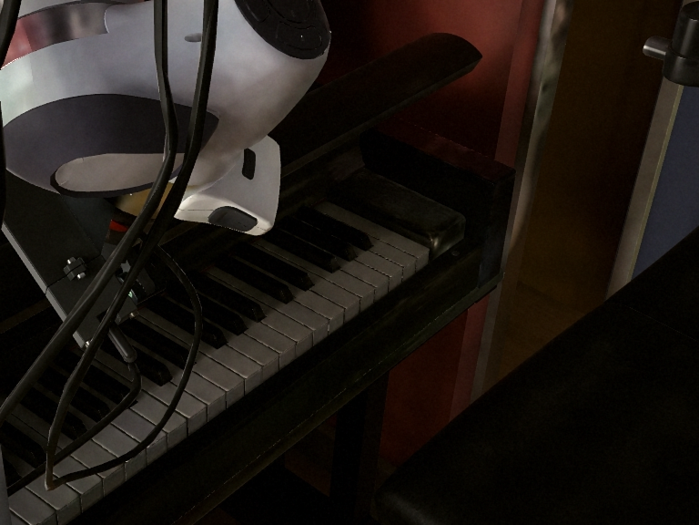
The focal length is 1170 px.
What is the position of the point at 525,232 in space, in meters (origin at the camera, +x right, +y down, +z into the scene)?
(0.246, -0.041, 1.641)

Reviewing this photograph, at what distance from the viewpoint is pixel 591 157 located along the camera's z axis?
7.246 ft

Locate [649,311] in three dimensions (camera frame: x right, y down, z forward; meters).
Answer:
(0.411, 0.067, 1.611)

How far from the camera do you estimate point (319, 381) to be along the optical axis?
3.648 ft

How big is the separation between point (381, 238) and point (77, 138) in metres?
0.712

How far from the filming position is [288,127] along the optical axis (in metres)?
1.005

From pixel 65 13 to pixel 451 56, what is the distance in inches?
25.17

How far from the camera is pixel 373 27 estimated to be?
1.532 m

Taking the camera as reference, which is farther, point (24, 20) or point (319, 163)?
point (319, 163)

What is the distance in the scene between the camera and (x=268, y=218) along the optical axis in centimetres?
73.1

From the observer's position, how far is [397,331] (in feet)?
3.933

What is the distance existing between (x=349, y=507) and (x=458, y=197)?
1.861 feet

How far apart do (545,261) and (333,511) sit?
0.904 m

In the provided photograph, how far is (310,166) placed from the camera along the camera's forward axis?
4.183 feet

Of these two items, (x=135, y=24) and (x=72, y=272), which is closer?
(x=135, y=24)

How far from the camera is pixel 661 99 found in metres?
2.054

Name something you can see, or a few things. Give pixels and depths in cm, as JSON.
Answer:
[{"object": "piano keyboard lid", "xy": [440, 64], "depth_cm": 113.2}]

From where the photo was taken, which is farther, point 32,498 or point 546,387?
point 546,387
